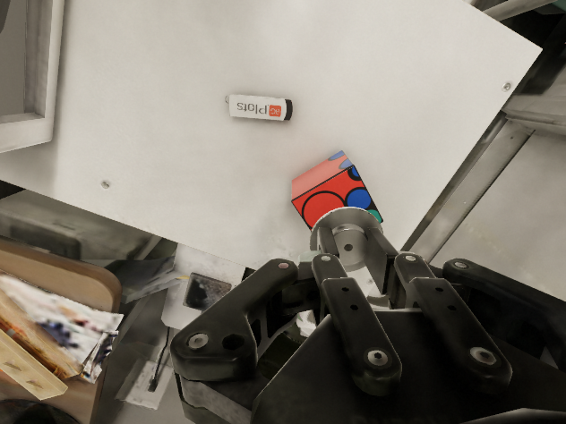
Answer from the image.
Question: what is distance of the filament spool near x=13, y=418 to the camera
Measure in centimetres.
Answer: It's about 57.7 cm away.

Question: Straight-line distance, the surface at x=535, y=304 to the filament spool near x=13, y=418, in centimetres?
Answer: Estimated: 89.6 cm.

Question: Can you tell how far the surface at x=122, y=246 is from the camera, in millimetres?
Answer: 871 mm.

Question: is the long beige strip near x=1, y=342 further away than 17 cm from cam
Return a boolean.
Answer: true

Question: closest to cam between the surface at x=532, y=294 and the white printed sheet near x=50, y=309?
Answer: Pretty sure it's the surface at x=532, y=294.

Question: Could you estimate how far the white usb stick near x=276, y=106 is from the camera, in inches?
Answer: Around 9.6 in.

